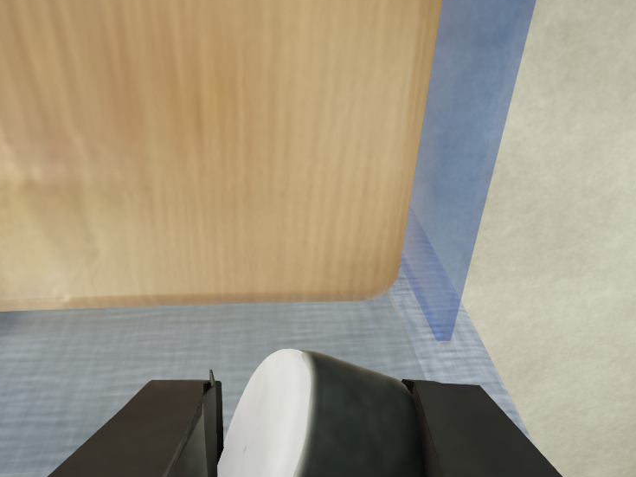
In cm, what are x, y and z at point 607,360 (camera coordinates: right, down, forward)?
(77.0, 32.4, 118.7)

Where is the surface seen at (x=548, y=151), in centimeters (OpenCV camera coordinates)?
(45.0, -16.9, 87.1)

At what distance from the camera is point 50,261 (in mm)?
145

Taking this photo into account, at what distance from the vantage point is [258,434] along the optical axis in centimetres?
6.4

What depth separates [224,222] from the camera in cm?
14.4

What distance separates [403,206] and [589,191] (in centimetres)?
94.6

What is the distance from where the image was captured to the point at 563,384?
1217 millimetres

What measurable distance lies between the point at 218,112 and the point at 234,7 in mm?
27

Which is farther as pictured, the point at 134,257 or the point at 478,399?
the point at 134,257

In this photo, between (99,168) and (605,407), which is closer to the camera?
(99,168)

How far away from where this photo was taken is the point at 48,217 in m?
0.137

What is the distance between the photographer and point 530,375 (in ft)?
3.888

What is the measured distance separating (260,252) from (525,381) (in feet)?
4.101

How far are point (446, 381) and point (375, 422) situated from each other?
159 mm

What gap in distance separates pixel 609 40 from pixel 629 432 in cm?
118.2

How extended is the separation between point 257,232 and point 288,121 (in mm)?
38

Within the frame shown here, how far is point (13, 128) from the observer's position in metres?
0.124

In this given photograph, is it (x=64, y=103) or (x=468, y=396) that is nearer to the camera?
(x=468, y=396)

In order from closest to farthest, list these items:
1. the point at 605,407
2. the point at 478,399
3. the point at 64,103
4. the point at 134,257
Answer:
the point at 478,399 → the point at 64,103 → the point at 134,257 → the point at 605,407

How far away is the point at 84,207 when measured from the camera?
0.449ft

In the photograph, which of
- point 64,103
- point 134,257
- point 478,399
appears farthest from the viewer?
point 134,257

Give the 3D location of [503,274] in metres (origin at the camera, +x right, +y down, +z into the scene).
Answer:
(0.419, 0.082, 1.010)

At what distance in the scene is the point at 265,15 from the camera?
0.116 metres
